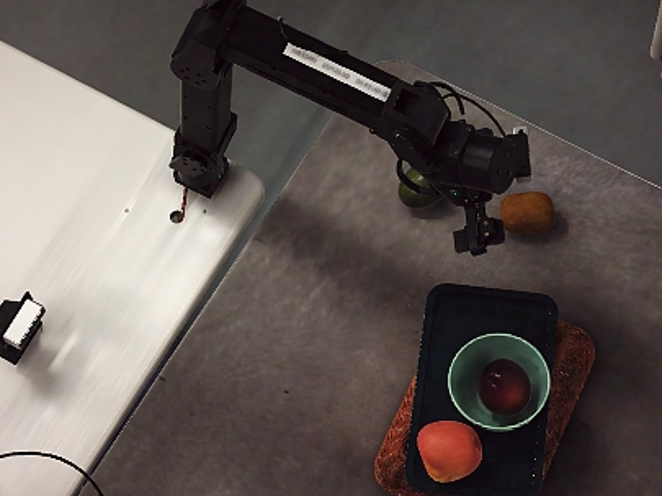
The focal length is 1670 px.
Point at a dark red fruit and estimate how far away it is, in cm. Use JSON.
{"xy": [510, 390], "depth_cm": 196.7}
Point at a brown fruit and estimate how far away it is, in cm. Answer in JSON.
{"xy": [535, 203], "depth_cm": 215.1}
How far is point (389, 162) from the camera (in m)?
2.239
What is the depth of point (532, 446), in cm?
200.7
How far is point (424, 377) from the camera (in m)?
2.042
